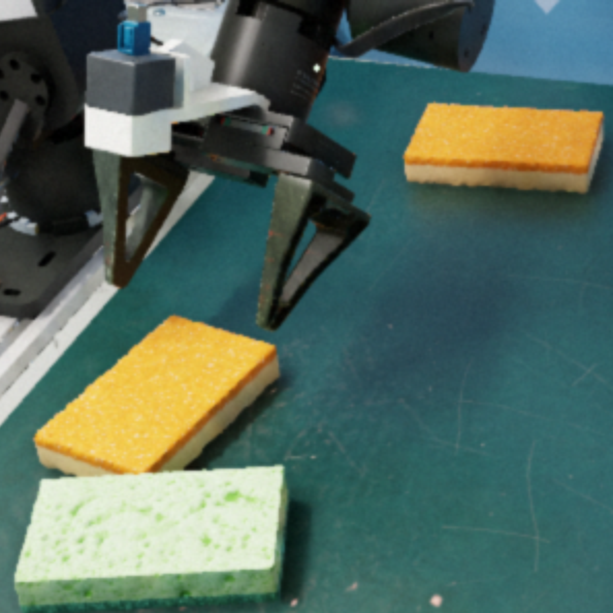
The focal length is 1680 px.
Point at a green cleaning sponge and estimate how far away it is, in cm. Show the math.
Location: (234, 527)
Edge pixels: (23, 547), (284, 533)
Apparent size = √((284 - 23)² + (547 - 533)²) = 261 px
Real size ≈ 11.7 cm
Depth = focal length · real size / apparent size = 1680 · 11.7 / 261 = 75.3 cm
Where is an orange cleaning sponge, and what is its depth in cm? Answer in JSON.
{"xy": [182, 360], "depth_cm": 86.3}
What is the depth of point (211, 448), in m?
0.834
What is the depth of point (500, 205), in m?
1.006
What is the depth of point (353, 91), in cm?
113.7
